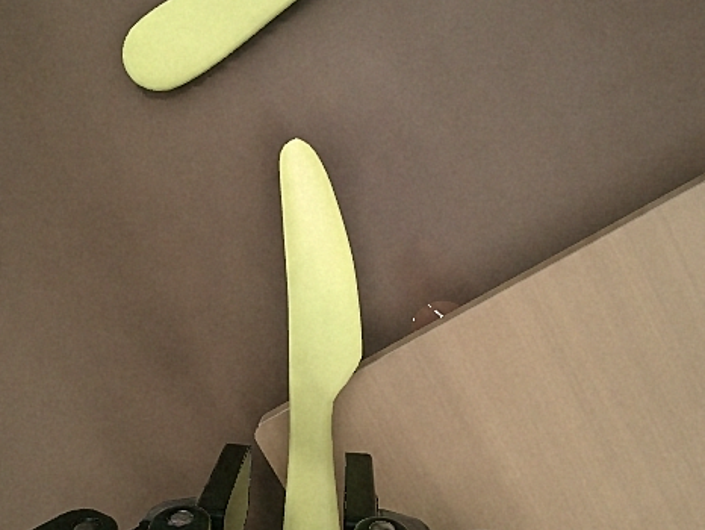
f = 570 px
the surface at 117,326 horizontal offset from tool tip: Left by 7 centimetres
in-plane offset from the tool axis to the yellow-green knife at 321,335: Right by 0 centimetres, then up by 4 centimetres
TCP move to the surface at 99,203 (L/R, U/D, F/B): Left by 7 centimetres, then up by 8 centimetres, then forward by 4 centimetres
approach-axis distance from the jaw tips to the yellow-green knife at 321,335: 2 centimetres
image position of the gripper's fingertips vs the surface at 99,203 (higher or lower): Lower
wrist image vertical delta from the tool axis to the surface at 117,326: Up by 4 centimetres
